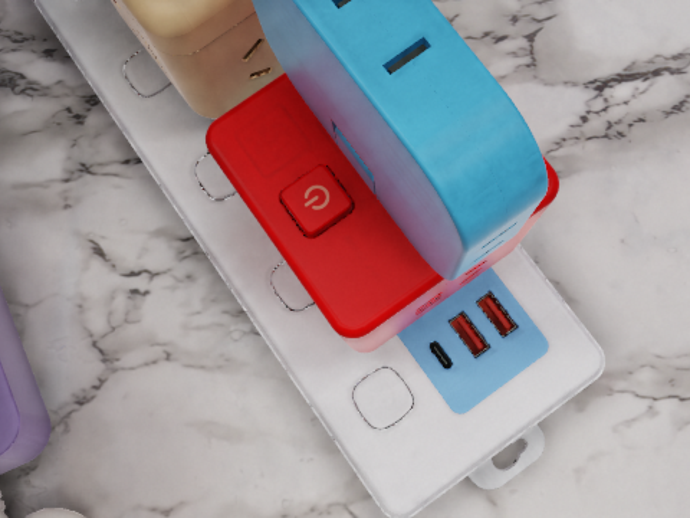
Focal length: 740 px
Prompt: Between the blue plug at (463, 190) and the spot at pixel (65, 58), how much farther out is the latter?
[A] 16.9 centimetres [B] 8.5 centimetres [C] 23.9 centimetres [D] 12.0 centimetres
Response: A

Prompt: Along the viewing direction, how far away is the spot at pixel (393, 366)?
[A] 46.5 centimetres [B] 9.7 centimetres [C] 21.2 centimetres
Response: C

Prompt: Which is the more distant of the spot at pixel (247, 422) and the spot at pixel (365, 474)?
[A] the spot at pixel (247, 422) [B] the spot at pixel (365, 474)
Response: A

Prompt: Say how far the blue plug at (463, 190) is from the spot at pixel (393, 366).
[A] 11.6 centimetres [B] 5.8 centimetres
Response: A

Prompt: Say the depth of the spot at pixel (237, 420).
[A] 24.3 centimetres [B] 15.1 centimetres
Response: A

Prompt: depth from camera for the spot at pixel (467, 344)
[A] 12.7 centimetres [B] 21.7 centimetres
Response: B

